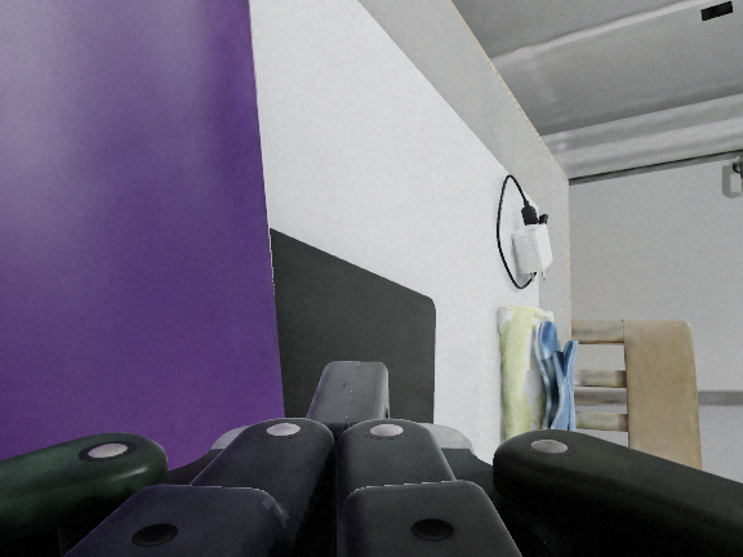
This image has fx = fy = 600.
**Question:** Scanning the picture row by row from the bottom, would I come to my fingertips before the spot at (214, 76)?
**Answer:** yes

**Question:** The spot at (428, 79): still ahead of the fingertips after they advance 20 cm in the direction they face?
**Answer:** yes

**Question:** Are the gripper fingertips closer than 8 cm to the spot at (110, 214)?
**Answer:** no

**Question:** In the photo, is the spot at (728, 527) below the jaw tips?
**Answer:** yes

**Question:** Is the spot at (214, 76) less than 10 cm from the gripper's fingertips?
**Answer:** no

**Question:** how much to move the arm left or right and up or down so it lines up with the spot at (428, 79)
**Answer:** right by 3.6 cm / up by 15.1 cm

